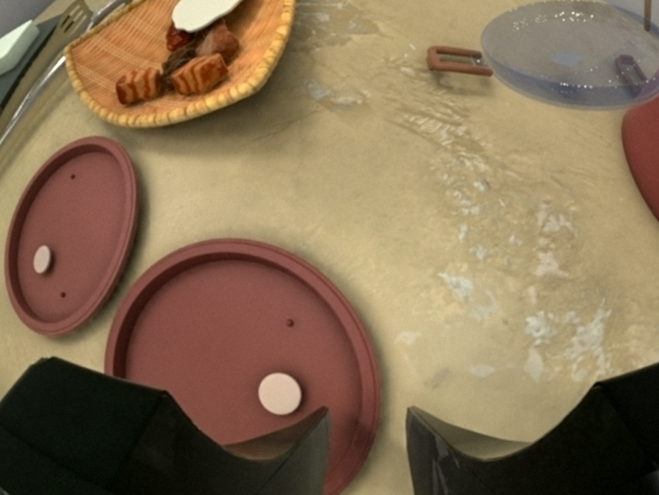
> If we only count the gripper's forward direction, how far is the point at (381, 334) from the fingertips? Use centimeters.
4.0 centimeters ahead.
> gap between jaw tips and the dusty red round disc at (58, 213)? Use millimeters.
The gap is 239 millimeters.
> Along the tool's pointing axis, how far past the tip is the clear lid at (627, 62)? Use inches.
Estimated 4.2 inches.
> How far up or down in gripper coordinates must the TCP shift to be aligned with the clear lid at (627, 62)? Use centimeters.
Go 14.6 centimeters up.
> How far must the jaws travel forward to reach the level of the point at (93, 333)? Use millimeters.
Estimated 30 millimeters.
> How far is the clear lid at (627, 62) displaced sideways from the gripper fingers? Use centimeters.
18.1 centimeters right, roughly.
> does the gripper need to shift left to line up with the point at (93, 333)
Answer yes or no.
Yes.
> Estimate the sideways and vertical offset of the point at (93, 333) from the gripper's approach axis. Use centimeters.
Move 16.0 centimeters left and 1.1 centimeters down.
